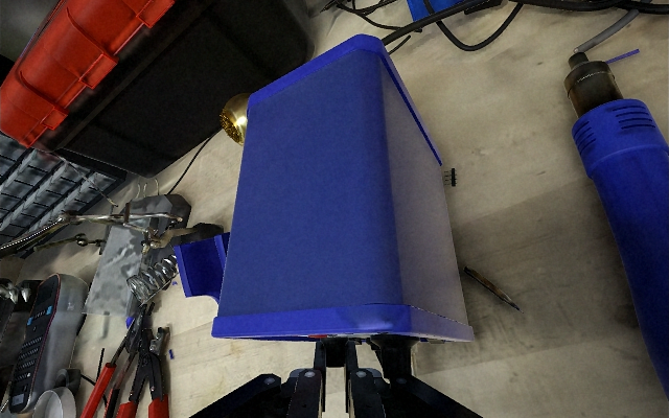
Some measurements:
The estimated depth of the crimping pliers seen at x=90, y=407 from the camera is 0.39 m.
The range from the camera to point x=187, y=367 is 0.34 m.
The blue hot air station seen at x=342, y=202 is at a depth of 0.13 m.
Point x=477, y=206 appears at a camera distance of 0.23 m.
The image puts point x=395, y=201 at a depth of 0.13 m.
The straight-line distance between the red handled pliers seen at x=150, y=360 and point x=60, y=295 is 0.26 m.
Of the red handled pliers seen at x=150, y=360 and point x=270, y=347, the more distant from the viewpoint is the red handled pliers seen at x=150, y=360.
